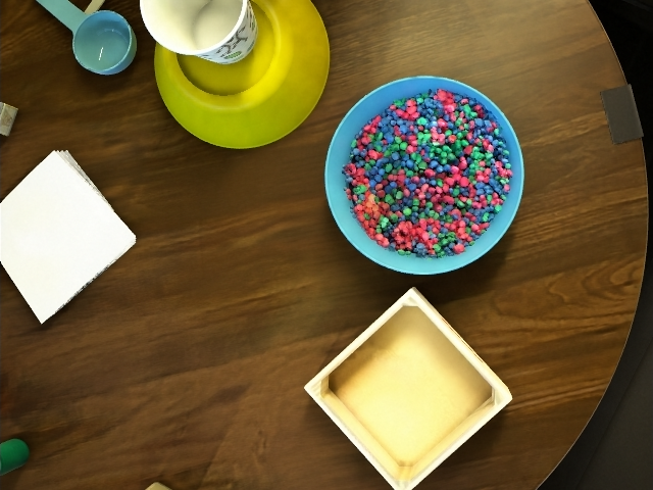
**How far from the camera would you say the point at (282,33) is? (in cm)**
Approx. 88.3 cm.

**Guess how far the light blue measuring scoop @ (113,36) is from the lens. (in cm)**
Approx. 96.8 cm.

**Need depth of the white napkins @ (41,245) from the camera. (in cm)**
Approx. 96.3 cm.

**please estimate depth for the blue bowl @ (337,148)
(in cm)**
Approx. 88.1 cm.

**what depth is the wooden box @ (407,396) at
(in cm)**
Approx. 92.2 cm.

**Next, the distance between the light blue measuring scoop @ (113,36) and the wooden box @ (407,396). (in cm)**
Approx. 45.4 cm.

